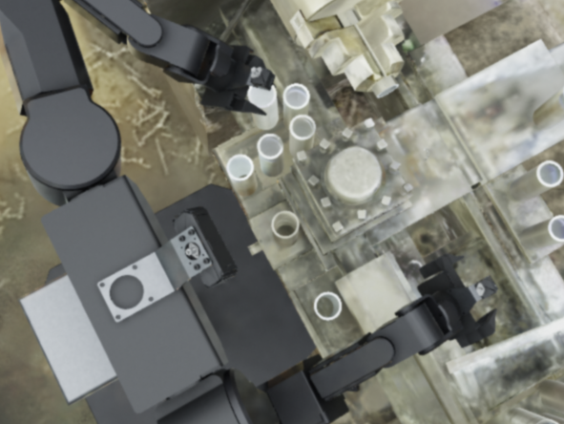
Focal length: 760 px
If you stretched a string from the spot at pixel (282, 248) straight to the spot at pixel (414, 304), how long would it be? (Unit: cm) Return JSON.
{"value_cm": 32.6}
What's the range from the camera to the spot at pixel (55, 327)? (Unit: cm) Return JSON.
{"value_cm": 103.1}
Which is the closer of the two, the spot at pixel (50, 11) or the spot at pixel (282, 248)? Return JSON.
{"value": "spot at pixel (50, 11)"}
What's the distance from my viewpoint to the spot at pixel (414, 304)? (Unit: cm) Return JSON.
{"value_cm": 116.0}
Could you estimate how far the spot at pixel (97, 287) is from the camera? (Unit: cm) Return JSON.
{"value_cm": 92.2}
